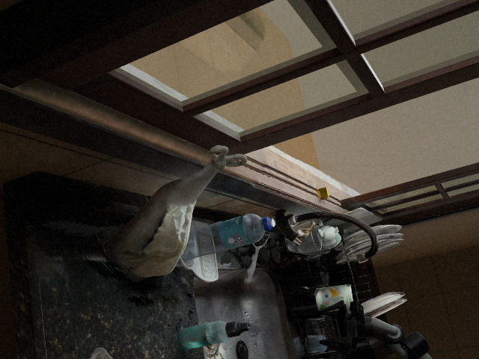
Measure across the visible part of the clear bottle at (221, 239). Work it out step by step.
True span ≈ 6.5 cm
Edge pixels: (217, 222), (225, 251)
Span in the image = √((225 - 217)² + (251 - 222)²) = 30 px
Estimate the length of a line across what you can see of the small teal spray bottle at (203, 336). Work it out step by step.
True span ≈ 4.4 cm
Edge pixels: (201, 324), (205, 346)
Span in the image = √((205 - 201)² + (346 - 324)²) = 22 px
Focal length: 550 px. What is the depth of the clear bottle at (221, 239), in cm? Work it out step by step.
Distance from the camera = focal length × true span / span in the image = 550 × 6.5 / 30 = 119.2 cm
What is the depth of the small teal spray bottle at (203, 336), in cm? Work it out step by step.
Distance from the camera = focal length × true span / span in the image = 550 × 4.4 / 22 = 110.0 cm
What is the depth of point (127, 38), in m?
0.602
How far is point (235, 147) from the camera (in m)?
1.040
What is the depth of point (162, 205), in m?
0.978
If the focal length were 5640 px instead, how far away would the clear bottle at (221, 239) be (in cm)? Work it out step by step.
Distance from the camera = focal length × true span / span in the image = 5640 × 6.5 / 30 = 1222.0 cm
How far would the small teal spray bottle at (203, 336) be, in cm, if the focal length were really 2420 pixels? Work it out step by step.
Distance from the camera = focal length × true span / span in the image = 2420 × 4.4 / 22 = 484.0 cm
